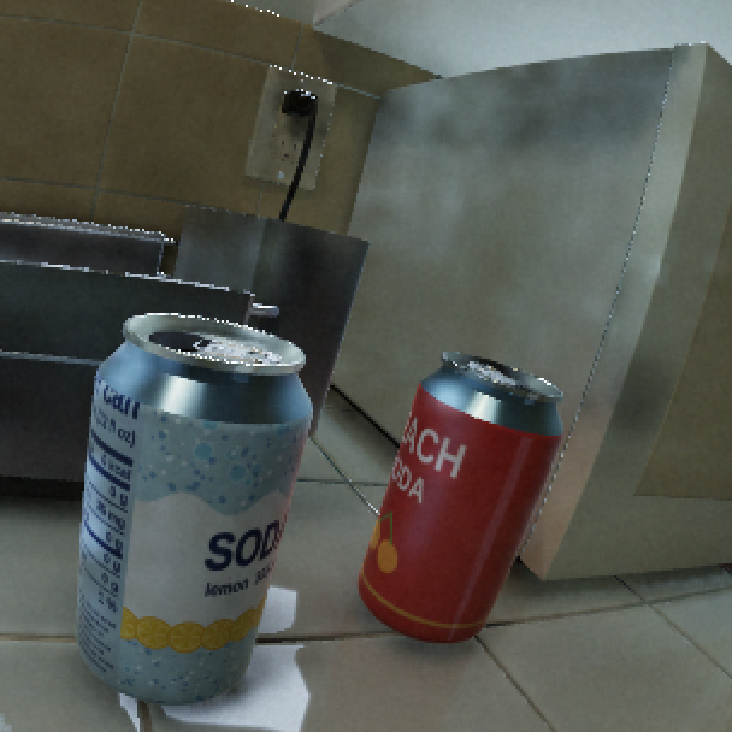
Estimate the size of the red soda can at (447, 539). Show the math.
Real size ≈ 12.9 cm
Endpoints: (414, 640), (505, 366)
Size in the image = √((505 - 414)² + (640 - 366)²) = 289 px
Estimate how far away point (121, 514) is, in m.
0.163
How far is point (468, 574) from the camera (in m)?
0.240
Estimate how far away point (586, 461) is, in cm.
28.7
